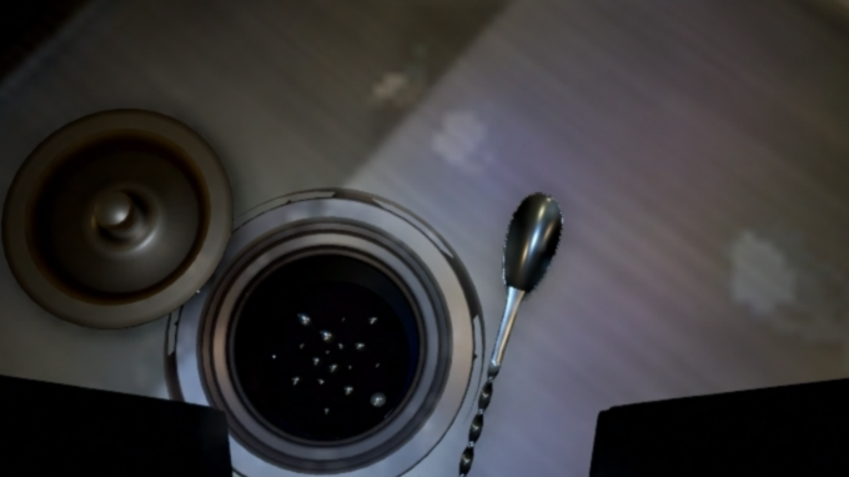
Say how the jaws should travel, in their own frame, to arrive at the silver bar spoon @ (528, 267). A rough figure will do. 0.05 m to the right, 0.08 m down, 0.18 m forward
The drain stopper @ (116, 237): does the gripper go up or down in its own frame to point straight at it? down
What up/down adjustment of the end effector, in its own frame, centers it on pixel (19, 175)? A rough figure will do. 0.05 m down
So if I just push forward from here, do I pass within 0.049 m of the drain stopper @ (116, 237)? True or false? false
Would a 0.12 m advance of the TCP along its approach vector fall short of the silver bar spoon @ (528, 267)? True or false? true
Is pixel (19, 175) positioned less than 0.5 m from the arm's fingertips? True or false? true
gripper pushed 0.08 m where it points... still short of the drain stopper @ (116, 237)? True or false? true
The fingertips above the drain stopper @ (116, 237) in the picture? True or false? false
